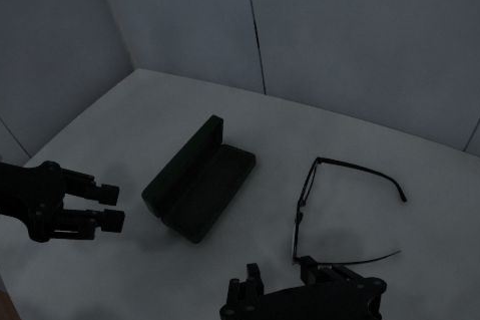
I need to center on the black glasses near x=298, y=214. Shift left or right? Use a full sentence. The side of the gripper that the black glasses near x=298, y=214 is on is the right.
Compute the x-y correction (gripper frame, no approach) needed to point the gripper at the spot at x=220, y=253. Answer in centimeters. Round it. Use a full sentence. Aligning the claw with the spot at x=220, y=253 in the gripper frame takes 4 centimeters to the left and 3 centimeters down.
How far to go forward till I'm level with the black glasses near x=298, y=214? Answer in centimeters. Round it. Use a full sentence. To be level with the black glasses near x=298, y=214, the gripper must still advance 10 centimeters.
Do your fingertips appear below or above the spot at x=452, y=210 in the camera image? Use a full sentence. The fingertips appear below the spot at x=452, y=210 in the camera image.
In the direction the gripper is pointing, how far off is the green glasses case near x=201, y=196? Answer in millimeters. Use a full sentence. Only counting the approach direction, the green glasses case near x=201, y=196 is forward of the fingertip plane by 207 millimeters.
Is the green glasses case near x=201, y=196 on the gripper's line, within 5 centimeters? nope
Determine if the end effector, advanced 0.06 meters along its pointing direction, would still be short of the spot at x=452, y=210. yep
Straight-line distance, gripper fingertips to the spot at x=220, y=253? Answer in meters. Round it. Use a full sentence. The spot at x=220, y=253 sits 0.15 meters from the gripper's fingertips.
